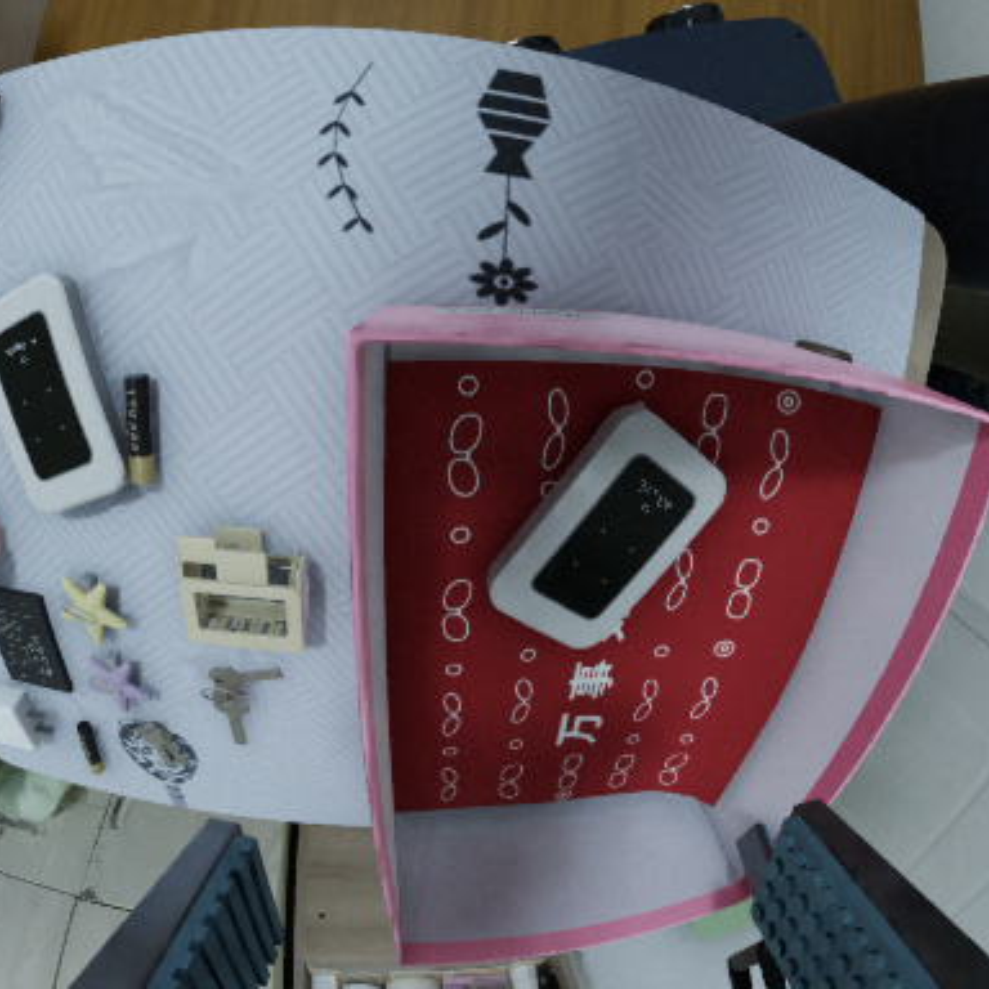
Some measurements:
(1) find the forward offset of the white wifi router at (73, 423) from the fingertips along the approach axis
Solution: Roughly 10.6 cm
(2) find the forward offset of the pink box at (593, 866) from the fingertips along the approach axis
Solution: Roughly 16.9 cm
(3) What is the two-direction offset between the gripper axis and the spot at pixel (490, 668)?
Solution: Left 0.1 cm, then down 3.6 cm
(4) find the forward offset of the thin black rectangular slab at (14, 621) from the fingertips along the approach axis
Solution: Roughly 13.6 cm
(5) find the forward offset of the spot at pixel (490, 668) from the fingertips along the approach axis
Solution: Roughly 16.0 cm
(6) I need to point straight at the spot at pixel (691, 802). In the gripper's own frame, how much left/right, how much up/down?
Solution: Right 13.3 cm, then down 16.4 cm
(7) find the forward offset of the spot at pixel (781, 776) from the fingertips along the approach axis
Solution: Roughly 14.2 cm
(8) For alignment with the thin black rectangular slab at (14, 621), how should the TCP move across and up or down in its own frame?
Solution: Left 25.0 cm, then down 2.4 cm
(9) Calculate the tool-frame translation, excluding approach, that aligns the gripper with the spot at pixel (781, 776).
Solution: Right 14.9 cm, then down 10.1 cm
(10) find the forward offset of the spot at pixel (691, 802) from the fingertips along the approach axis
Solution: Roughly 21.0 cm
